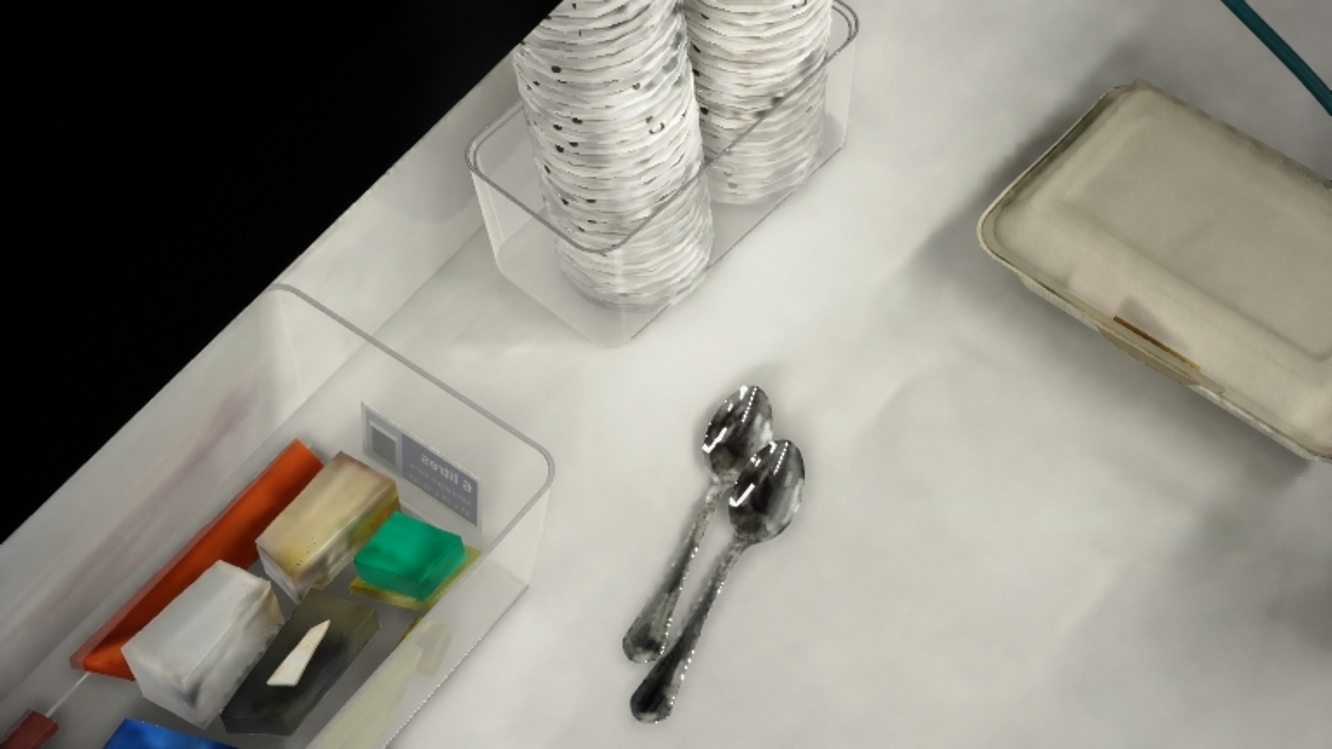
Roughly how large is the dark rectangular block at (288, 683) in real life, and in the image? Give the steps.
Actual span ~ 8.3 cm
Edges: (250, 735), (351, 600)
Span in pixels = sqrt((351 - 250)**2 + (735 - 600)**2) = 169 px
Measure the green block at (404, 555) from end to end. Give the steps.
Actual span ~ 4.6 cm
Edges: (367, 541), (450, 573)
Span in pixels = sqrt((450 - 367)**2 + (573 - 541)**2) = 89 px
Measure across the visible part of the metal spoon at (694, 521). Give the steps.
Actual span ~ 16.3 cm
Edges: (626, 655), (762, 390)
Span in pixels = sqrt((762 - 626)**2 + (655 - 390)**2) = 298 px
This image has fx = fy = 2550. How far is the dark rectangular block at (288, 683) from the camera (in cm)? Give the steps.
Depth = focal length * actual span / span in pixels = 2550 * 8.3 / 169 = 125.2 cm
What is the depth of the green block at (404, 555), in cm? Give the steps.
Depth = focal length * actual span / span in pixels = 2550 * 4.6 / 89 = 131.8 cm
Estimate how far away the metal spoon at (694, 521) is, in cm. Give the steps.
Depth = focal length * actual span / span in pixels = 2550 * 16.3 / 298 = 139.5 cm
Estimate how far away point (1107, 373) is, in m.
1.369
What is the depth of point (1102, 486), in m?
1.331
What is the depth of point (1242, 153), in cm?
135.1
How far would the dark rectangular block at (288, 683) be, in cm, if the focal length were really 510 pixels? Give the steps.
Depth = focal length * actual span / span in pixels = 510 * 8.3 / 169 = 25.0 cm
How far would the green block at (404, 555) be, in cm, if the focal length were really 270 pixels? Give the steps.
Depth = focal length * actual span / span in pixels = 270 * 4.6 / 89 = 14.0 cm
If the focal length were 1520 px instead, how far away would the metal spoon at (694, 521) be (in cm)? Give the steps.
Depth = focal length * actual span / span in pixels = 1520 * 16.3 / 298 = 83.1 cm
